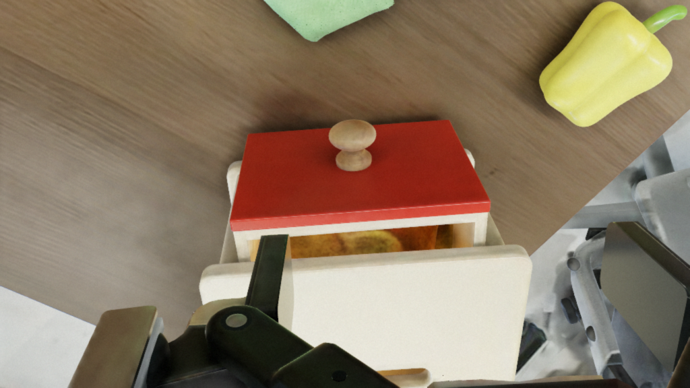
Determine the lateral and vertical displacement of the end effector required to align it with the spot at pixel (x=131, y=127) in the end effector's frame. To line the gripper up with the spot at pixel (x=131, y=127) in its own frame, it should move 14.6 cm left and 1.4 cm down.
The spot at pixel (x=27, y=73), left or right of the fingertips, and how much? About 19.4 cm left.
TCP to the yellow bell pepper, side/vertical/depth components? The fingertips need to go 10.7 cm right, 3.3 cm up and 12.9 cm forward.
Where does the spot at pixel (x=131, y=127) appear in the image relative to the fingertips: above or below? In the image, the spot at pixel (x=131, y=127) is above the fingertips.
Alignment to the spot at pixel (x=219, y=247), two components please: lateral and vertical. The move is 10.5 cm left and 10.0 cm down.
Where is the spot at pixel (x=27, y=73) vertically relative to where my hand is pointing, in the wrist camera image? Go 1.8 cm up.
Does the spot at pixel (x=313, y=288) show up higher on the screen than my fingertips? No.
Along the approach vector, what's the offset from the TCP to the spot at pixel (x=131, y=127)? Approximately 17.2 cm.
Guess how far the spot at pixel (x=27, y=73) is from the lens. It's about 31.2 cm away.
